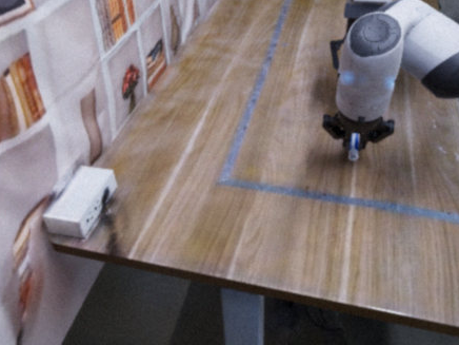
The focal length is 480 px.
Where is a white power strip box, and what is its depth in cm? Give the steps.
Pixel: (82, 205)
Edge pixels: (59, 234), (101, 168)
Size in pixels = √((101 − 59)² + (234 − 168)²) = 78 px
True size ≈ 14.4 cm
Depth = focal length × true size ÷ size in pixels = 480 × 14.4 ÷ 78 = 88.6 cm
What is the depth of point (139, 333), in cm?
164.5
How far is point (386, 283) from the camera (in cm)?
73.0
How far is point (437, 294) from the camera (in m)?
0.709
